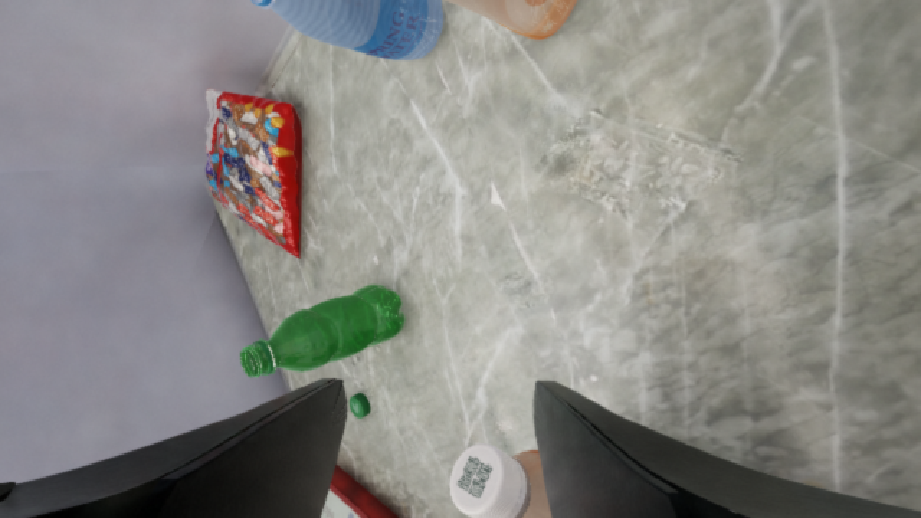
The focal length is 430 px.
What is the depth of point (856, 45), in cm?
20.6
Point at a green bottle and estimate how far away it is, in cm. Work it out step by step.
Location: (325, 341)
Edge pixels: (241, 363), (402, 305)
Size in the image = √((402 - 241)² + (363 - 305)²) = 171 px
Real size ≈ 15.4 cm
Depth = focal length × real size / size in the image = 430 × 15.4 / 171 = 38.7 cm
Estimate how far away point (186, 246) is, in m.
0.69
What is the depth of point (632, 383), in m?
0.31
